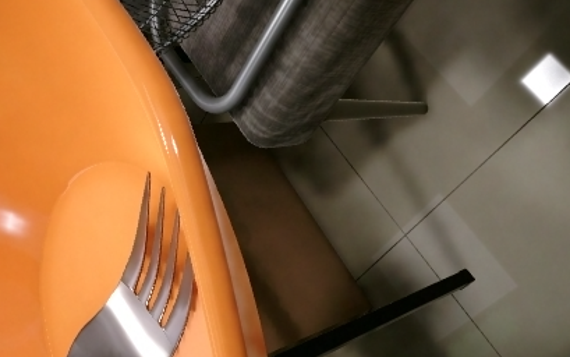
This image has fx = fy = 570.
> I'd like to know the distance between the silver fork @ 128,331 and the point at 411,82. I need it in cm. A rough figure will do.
102
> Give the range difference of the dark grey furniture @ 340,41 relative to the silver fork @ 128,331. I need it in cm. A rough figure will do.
53
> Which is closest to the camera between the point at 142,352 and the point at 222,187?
point at 142,352
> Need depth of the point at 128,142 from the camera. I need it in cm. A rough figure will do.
14
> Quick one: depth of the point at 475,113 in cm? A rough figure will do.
103
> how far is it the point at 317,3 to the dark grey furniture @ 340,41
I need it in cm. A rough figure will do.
5
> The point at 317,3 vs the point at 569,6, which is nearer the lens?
point at 317,3
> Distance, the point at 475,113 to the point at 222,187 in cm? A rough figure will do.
51
